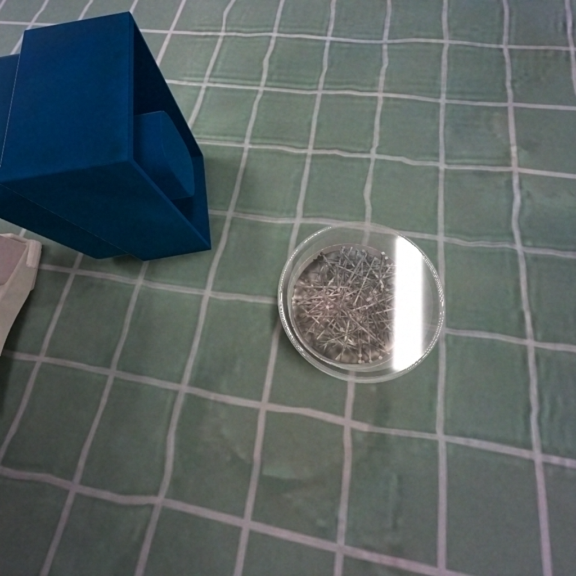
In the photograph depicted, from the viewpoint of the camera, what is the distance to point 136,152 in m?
0.09

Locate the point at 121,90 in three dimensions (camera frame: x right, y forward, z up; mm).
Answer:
(-52, 71, 61)

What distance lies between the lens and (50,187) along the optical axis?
70 millimetres

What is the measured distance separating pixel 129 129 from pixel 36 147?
0.03m

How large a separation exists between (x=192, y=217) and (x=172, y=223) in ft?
0.12

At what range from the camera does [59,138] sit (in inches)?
2.68

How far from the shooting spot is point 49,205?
7.7 cm

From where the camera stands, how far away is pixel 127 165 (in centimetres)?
6.7

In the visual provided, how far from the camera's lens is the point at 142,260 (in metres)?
0.13

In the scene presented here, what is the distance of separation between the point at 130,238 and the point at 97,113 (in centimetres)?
4.7

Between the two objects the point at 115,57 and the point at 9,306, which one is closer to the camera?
the point at 115,57

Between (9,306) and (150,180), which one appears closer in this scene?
(150,180)

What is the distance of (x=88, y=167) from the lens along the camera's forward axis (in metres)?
0.07

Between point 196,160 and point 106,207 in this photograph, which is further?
point 196,160

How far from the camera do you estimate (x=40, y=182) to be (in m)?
0.07

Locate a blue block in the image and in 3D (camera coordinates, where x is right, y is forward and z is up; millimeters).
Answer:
(70, 111), at (-66, 70, 54)

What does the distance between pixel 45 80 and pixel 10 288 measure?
9.9cm

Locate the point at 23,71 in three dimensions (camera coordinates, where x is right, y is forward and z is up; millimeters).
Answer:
(-87, 76, 71)
